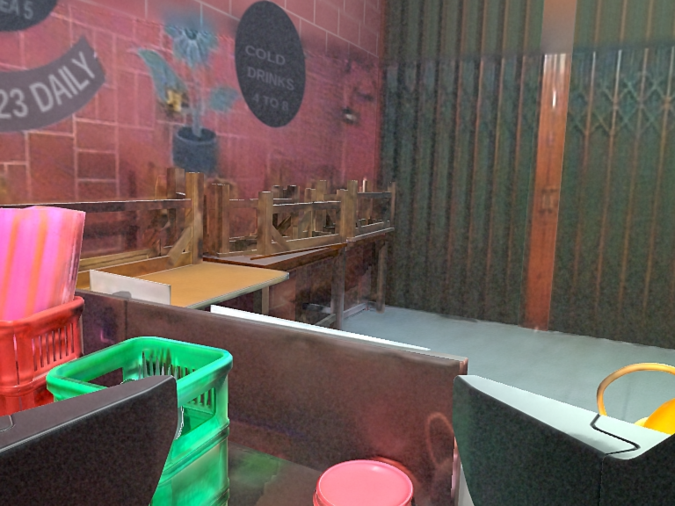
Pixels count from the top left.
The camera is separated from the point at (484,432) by 0.09 metres.
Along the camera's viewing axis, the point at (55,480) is 0.07 metres out.
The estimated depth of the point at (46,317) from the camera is 0.53 metres.
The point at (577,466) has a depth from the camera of 0.06 metres.
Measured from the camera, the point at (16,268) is 0.55 metres away.
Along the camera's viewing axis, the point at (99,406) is 0.08 metres out.
